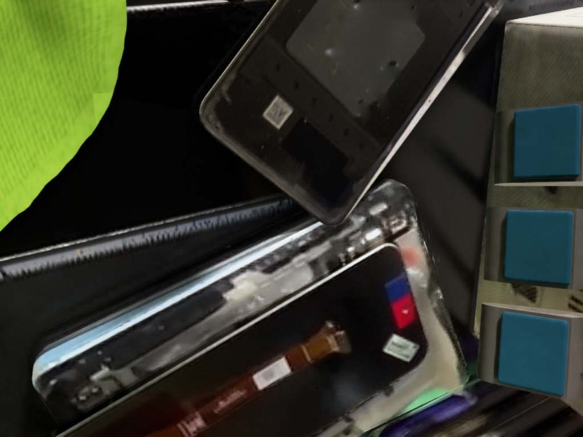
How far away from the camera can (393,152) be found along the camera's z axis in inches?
7.42

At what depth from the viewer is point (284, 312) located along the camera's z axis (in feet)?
0.615

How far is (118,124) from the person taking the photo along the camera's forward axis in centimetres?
15.1

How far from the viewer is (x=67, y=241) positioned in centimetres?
15.9

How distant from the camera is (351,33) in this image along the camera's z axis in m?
0.167

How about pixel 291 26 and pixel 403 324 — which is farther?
pixel 403 324

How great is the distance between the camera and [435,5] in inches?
6.96

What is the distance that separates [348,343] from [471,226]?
95 mm

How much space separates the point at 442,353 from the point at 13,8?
0.227m

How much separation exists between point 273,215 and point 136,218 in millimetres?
57

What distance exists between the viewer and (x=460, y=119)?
0.220 metres

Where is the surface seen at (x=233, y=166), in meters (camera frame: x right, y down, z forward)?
(-0.021, -0.019, 0.172)

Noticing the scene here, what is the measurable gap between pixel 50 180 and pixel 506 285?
21.5cm

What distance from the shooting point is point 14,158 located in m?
0.139

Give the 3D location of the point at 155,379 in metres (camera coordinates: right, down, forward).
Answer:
(-0.049, 0.059, 0.175)

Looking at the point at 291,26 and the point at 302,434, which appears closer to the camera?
the point at 291,26

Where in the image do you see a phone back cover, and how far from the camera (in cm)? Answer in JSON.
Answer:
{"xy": [348, 112], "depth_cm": 17.6}

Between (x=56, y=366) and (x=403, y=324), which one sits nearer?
(x=56, y=366)
